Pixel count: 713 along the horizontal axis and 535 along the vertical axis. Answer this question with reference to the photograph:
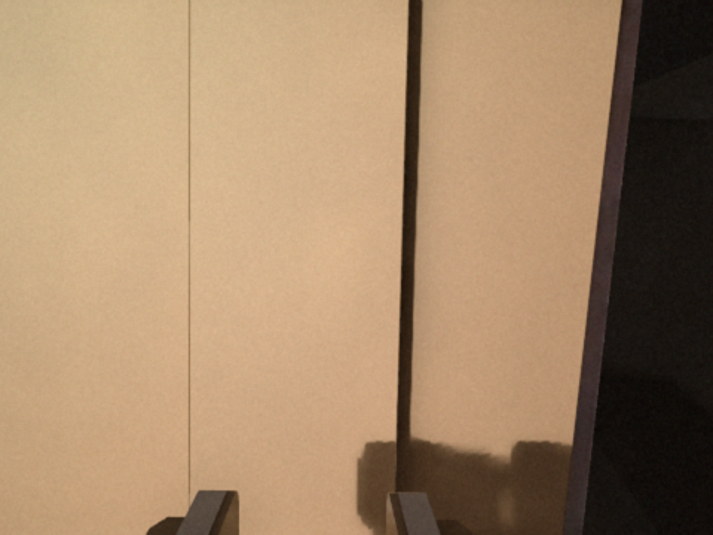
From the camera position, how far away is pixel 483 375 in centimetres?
20.7

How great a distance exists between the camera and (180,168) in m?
0.201

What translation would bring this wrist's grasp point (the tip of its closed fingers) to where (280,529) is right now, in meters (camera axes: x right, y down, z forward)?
(-0.011, 0.014, 0.061)

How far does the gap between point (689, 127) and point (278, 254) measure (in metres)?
0.869

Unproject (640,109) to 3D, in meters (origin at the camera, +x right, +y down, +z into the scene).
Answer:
(0.288, -0.160, 0.860)

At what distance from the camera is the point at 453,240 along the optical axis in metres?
0.205

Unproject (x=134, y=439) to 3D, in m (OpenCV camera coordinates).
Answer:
(-0.055, 0.043, 0.208)

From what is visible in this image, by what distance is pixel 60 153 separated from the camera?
7.96 inches

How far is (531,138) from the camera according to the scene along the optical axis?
201mm

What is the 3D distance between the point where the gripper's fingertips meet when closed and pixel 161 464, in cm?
7.4

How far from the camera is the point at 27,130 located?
0.663ft

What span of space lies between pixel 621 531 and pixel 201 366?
1.705 feet

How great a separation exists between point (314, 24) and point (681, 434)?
685 millimetres

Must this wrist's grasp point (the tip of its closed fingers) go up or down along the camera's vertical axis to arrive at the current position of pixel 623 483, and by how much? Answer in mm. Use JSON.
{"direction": "down", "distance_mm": 112}

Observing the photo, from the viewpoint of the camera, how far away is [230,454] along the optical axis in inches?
8.15

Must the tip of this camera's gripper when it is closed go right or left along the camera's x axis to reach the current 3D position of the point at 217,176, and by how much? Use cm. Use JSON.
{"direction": "left", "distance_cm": 2.5}

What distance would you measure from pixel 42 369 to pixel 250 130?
0.259ft

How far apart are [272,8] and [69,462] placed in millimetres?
122

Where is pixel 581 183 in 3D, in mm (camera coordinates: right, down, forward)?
(53, -20, 201)

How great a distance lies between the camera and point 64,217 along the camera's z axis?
0.669 feet

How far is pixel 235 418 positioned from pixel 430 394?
0.158 feet

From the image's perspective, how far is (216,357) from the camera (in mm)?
205
